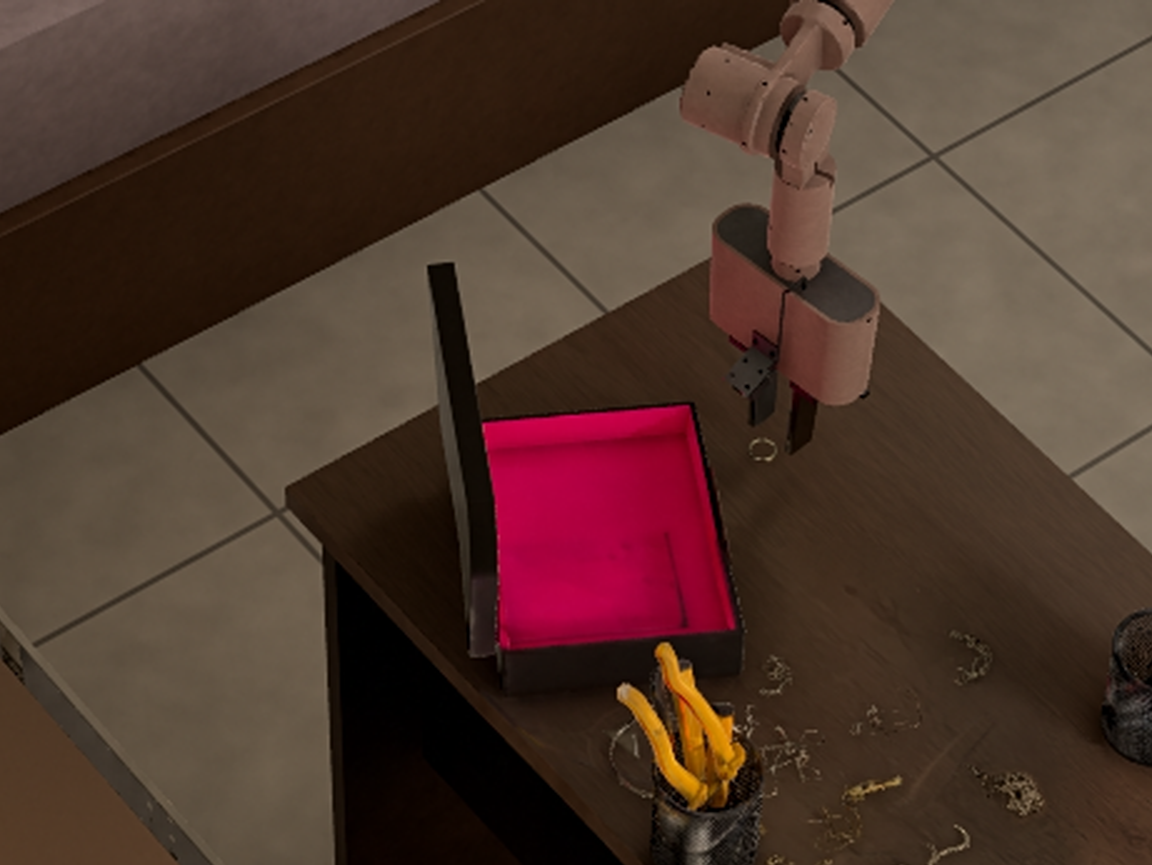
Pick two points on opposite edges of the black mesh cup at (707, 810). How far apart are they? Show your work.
True span: about 7.8 cm
Edge pixels: (652, 810), (759, 810)
Apparent span = 759 - 652 = 107 px
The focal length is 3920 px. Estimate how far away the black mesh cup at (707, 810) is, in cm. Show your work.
Depth = focal length * true span / apparent span = 3920 * 7.8 / 107 = 285.8 cm
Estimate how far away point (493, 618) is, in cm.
293.0
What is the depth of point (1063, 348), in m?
4.294
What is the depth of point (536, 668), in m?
2.987
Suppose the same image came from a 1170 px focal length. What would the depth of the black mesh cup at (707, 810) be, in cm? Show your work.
Depth = focal length * true span / apparent span = 1170 * 7.8 / 107 = 85.3 cm
